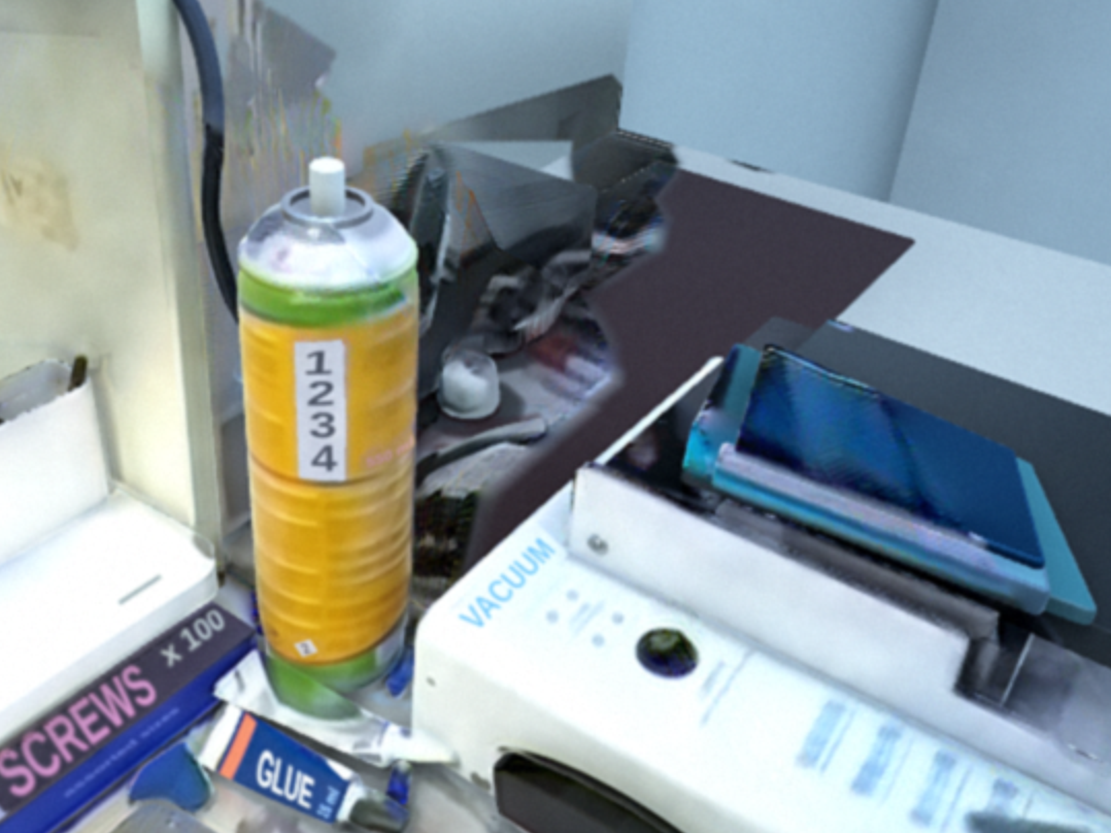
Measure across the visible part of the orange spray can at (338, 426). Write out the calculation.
Actual size ≈ 6.3 cm
Opposite edges: (245, 426), (415, 426)
Size in the image = 415 - 245 = 170 px
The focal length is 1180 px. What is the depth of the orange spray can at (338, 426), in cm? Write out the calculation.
Depth = focal length · actual size / size in the image = 1180 · 6.3 / 170 = 43.7 cm
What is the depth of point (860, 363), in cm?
51.5
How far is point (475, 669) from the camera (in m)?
0.431
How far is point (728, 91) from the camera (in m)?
1.333
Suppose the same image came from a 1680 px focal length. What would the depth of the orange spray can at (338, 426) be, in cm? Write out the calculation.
Depth = focal length · actual size / size in the image = 1680 · 6.3 / 170 = 62.3 cm
